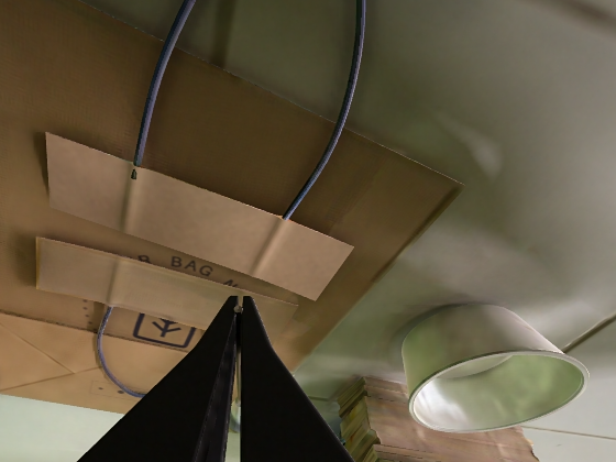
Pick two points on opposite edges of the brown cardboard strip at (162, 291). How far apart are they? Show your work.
Actual size ≈ 15.7 cm
Endpoints: (36, 261), (286, 322)
Size in pixels = √((286 - 36)² + (322 - 261)²) = 257 px
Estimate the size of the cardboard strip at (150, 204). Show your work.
Actual size ≈ 15.9 cm
Endpoints: (47, 168), (337, 271)
Size in pixels = √((337 - 47)² + (271 - 168)²) = 308 px
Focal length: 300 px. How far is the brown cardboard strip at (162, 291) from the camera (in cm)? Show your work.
Distance = focal length × actual size / size in pixels = 300 × 15.7 / 257 = 18.3 cm
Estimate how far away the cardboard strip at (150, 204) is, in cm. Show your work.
Distance = focal length × actual size / size in pixels = 300 × 15.9 / 308 = 15.5 cm
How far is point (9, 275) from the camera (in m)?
0.184
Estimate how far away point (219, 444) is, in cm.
8.0
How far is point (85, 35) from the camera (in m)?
0.114
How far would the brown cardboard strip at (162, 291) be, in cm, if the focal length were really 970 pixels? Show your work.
Distance = focal length × actual size / size in pixels = 970 × 15.7 / 257 = 59.3 cm
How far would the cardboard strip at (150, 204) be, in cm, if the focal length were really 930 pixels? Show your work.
Distance = focal length × actual size / size in pixels = 930 × 15.9 / 308 = 48.0 cm
